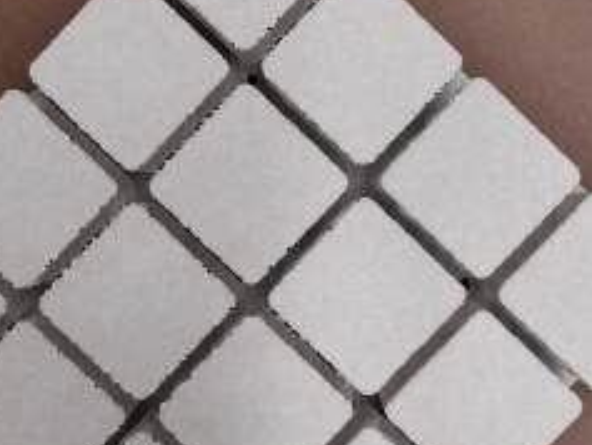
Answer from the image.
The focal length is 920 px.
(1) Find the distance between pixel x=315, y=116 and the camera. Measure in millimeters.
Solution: 178 millimeters
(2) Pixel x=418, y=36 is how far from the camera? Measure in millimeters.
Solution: 177 millimeters
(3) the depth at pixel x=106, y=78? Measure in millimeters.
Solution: 178 millimeters
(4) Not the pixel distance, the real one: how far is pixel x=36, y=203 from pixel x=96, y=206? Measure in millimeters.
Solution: 12 millimeters
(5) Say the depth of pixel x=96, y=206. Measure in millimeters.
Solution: 179 millimeters
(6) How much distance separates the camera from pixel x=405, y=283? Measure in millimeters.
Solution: 179 millimeters
